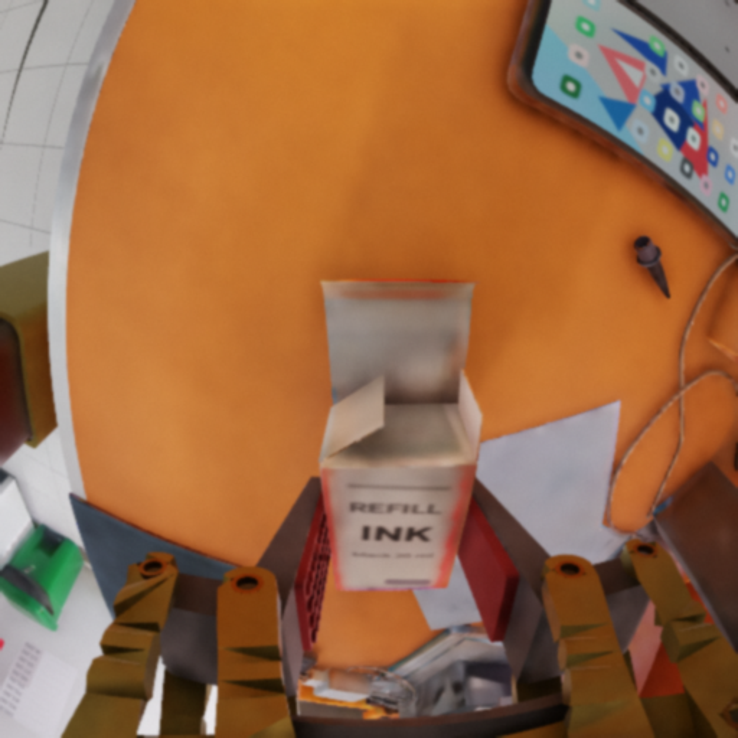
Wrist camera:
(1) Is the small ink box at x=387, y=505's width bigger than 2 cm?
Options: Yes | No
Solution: Yes
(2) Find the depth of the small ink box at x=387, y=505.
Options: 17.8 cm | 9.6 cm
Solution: 9.6 cm
